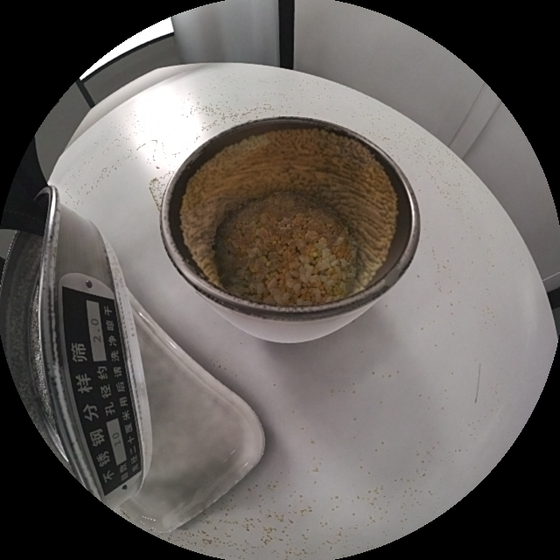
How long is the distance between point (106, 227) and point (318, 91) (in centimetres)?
35.7

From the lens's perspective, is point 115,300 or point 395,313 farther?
point 395,313

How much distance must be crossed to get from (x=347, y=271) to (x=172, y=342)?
0.094 metres

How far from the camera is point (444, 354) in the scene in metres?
0.095

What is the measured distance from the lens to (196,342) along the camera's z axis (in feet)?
0.340

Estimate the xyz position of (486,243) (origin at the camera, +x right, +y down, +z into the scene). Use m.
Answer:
(0.219, -0.038, 0.122)

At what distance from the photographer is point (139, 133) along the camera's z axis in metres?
0.194

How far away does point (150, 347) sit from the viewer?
0.099 m

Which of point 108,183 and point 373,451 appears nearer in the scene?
point 373,451

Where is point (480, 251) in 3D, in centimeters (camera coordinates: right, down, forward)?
(19.7, -2.8, 11.9)

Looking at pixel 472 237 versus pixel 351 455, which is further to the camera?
pixel 472 237

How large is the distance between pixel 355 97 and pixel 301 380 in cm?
39.3

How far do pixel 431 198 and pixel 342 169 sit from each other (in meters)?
0.145

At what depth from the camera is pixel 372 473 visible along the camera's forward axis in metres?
0.073

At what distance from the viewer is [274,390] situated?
0.095 metres

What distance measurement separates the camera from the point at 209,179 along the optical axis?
59mm

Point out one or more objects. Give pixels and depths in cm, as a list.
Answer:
- granule (241, 275): 7.4 cm
- metal cup (382, 231): 5.8 cm
- grains (290, 256): 7.6 cm

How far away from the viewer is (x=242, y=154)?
0.201 ft
